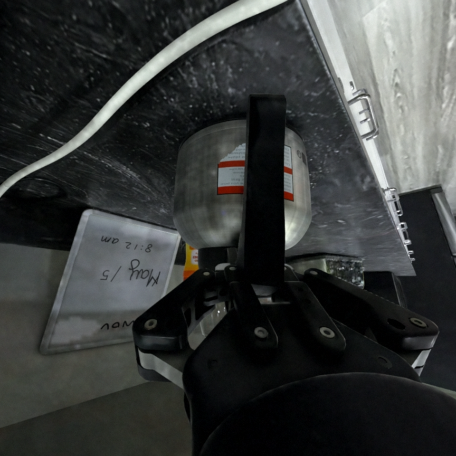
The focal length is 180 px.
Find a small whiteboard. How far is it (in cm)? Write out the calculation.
Position in the image: (103, 287)
Edge pixels: (94, 346), (134, 219)
Apparent size = sqrt((134 - 94)^2 + (346 - 219)^2) = 133 px
True size ≈ 35.2 cm
Depth = focal length * true size / apparent size = 180 * 35.2 / 133 = 47.6 cm
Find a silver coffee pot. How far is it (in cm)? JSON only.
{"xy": [262, 199], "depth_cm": 11.1}
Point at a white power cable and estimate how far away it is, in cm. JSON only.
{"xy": [0, 190], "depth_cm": 26.1}
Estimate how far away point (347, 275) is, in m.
0.854
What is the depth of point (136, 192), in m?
0.363
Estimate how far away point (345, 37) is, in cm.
74.4
